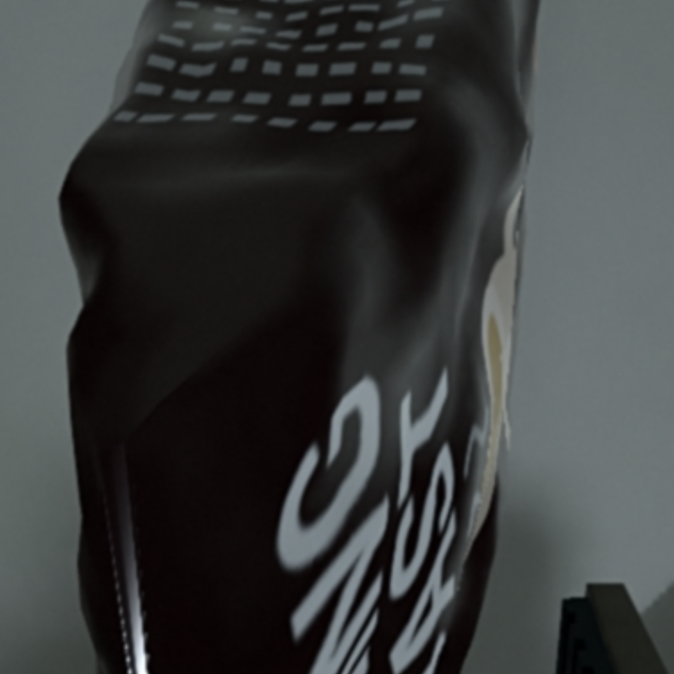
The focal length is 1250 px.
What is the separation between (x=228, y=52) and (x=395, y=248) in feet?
0.134

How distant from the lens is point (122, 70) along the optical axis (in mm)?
156

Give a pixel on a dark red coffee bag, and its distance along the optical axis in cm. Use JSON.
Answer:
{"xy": [264, 147], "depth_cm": 13.4}

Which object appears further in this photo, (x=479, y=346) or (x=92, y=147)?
(x=479, y=346)

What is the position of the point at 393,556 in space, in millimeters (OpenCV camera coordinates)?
(6, 25, 147)

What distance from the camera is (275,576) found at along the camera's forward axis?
0.118 meters

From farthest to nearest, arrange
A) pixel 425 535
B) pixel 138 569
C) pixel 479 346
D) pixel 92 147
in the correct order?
pixel 479 346, pixel 425 535, pixel 92 147, pixel 138 569

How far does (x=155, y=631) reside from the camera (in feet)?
0.342

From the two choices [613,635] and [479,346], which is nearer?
[613,635]

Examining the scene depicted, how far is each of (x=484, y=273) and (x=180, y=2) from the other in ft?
0.185

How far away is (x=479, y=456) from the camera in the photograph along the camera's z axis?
0.578 ft

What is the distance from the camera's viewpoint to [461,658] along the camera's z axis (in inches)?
8.88

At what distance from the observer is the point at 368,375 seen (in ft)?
0.412

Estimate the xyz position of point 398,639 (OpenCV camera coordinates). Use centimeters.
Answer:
(0.7, 3.6, 15.7)

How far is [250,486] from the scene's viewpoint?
108 mm

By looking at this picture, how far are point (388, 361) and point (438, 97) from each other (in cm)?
3.5

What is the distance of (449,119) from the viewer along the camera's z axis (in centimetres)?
14.3
